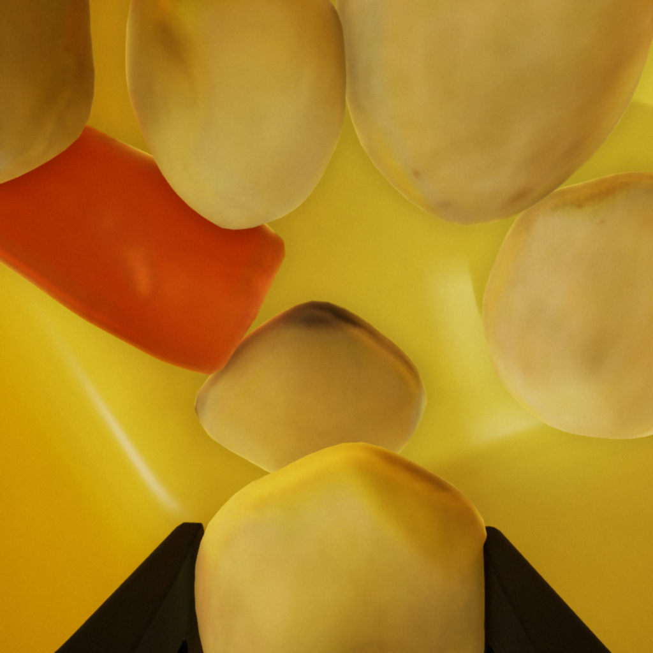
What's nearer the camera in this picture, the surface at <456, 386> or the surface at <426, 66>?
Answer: surface at <426, 66>
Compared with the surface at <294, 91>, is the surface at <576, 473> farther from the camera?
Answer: yes
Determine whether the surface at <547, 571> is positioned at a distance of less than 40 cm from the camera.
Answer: yes
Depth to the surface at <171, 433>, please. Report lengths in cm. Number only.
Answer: 17.9
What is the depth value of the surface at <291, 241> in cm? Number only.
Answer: 15.9
